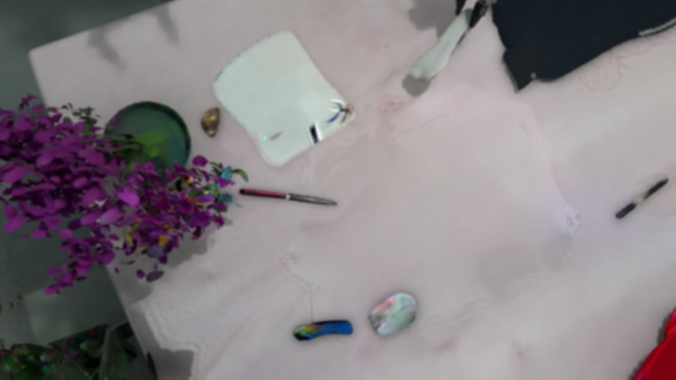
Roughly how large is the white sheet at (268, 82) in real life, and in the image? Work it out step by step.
Actual size ≈ 24.4 cm
Endpoints: (243, 50), (315, 142)
Size in the image = √((315 - 243)² + (142 - 50)²) = 117 px
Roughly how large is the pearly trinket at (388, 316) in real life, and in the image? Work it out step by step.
Actual size ≈ 9.6 cm
Endpoints: (371, 325), (414, 304)
Size in the image = √((414 - 371)² + (325 - 304)²) = 48 px
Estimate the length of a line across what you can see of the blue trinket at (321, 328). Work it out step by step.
Actual size ≈ 11.4 cm
Endpoints: (293, 334), (350, 324)
Size in the image = √((350 - 293)² + (334 - 324)²) = 58 px
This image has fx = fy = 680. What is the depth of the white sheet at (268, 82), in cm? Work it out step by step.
Distance from the camera = focal length × actual size / size in the image = 680 × 24.4 / 117 = 141.8 cm
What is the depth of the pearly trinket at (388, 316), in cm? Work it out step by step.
Distance from the camera = focal length × actual size / size in the image = 680 × 9.6 / 48 = 136.0 cm
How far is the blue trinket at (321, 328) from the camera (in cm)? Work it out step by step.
Distance from the camera = focal length × actual size / size in the image = 680 × 11.4 / 58 = 133.7 cm
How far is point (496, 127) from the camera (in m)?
1.42
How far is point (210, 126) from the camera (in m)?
1.40
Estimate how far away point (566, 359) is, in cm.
136.4
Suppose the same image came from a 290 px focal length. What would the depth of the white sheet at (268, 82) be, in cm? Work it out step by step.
Distance from the camera = focal length × actual size / size in the image = 290 × 24.4 / 117 = 60.5 cm
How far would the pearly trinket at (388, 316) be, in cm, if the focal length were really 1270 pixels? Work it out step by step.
Distance from the camera = focal length × actual size / size in the image = 1270 × 9.6 / 48 = 254.0 cm
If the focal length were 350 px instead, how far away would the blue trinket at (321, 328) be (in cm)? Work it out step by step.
Distance from the camera = focal length × actual size / size in the image = 350 × 11.4 / 58 = 68.8 cm
